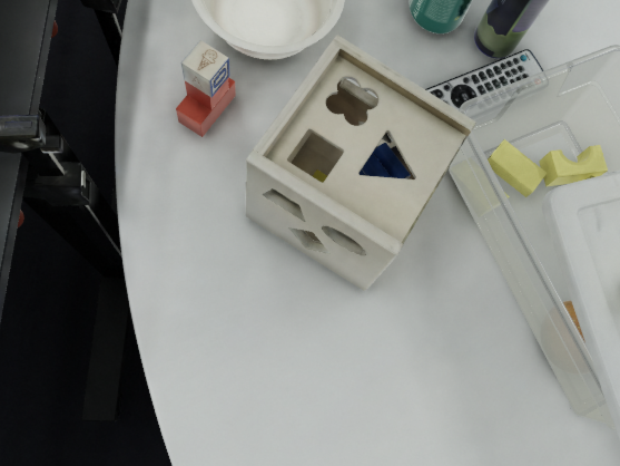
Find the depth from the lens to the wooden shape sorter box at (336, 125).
54.0 centimeters.
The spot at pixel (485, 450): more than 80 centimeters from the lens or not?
No.
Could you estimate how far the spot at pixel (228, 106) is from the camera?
67.9 centimeters.
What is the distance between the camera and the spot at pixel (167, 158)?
65.7 centimeters.
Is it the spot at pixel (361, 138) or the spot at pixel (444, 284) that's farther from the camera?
The spot at pixel (444, 284).
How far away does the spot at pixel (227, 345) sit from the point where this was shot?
61.0 centimeters.
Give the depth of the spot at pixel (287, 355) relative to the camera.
61.2 centimeters.
